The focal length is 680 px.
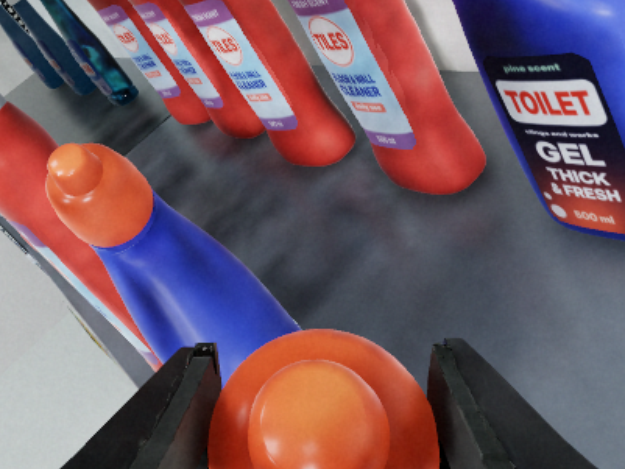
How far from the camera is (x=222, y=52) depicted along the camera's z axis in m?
0.555

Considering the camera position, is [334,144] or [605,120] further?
[334,144]

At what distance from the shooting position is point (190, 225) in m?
0.259

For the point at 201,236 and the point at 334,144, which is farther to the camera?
the point at 334,144

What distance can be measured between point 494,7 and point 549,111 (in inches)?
2.29

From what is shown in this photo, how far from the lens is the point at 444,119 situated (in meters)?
0.448

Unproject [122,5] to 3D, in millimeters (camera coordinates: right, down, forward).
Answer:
(-212, -256, 753)

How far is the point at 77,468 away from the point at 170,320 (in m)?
0.174

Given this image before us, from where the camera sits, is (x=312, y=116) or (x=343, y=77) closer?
(x=343, y=77)

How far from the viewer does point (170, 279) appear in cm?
23.7

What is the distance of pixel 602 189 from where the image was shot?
341 mm

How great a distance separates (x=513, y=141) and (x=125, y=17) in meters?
0.545

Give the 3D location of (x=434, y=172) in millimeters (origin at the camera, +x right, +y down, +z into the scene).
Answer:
(82, -42, 461)

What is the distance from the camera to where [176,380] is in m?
0.084

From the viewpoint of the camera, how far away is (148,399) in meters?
0.079

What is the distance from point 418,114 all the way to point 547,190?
4.04 inches

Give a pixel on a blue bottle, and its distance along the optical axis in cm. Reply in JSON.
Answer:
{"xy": [610, 77], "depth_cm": 29.0}

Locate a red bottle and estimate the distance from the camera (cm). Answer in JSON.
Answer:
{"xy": [371, 80], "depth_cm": 42.8}

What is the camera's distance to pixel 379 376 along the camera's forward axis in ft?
0.265
